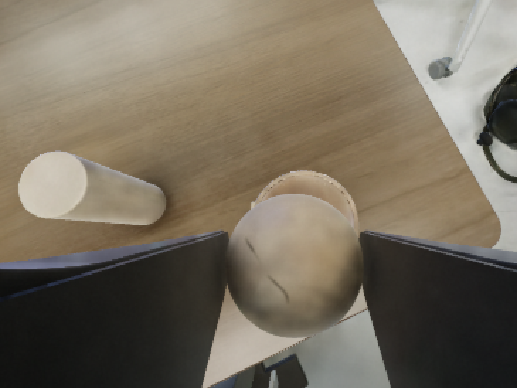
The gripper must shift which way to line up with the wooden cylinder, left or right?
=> Should be left.
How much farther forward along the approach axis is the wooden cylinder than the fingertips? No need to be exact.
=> Roughly 0.04 m.
